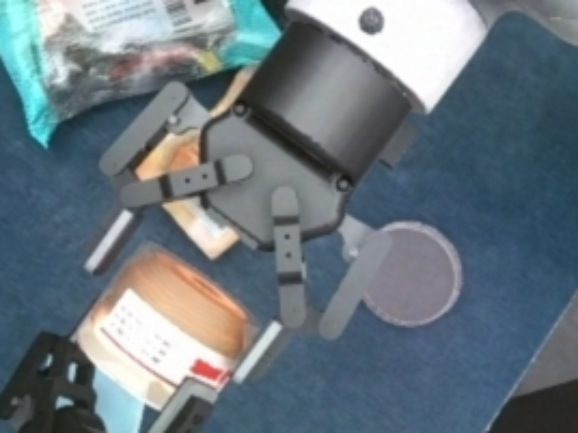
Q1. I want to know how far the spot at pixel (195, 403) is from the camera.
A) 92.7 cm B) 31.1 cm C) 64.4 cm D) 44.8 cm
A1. D)

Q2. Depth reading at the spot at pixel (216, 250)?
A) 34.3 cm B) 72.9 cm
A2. B)

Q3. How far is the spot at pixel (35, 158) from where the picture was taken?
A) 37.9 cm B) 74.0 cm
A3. B)

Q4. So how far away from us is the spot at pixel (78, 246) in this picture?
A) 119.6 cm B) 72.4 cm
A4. B)

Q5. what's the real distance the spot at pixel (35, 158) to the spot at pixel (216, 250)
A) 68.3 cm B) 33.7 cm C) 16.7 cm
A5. C)

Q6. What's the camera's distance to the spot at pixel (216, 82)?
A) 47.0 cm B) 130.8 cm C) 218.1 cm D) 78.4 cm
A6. D)

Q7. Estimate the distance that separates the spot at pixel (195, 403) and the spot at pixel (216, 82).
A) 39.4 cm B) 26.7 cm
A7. A)

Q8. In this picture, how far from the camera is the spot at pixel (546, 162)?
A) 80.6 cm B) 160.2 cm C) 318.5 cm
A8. A)

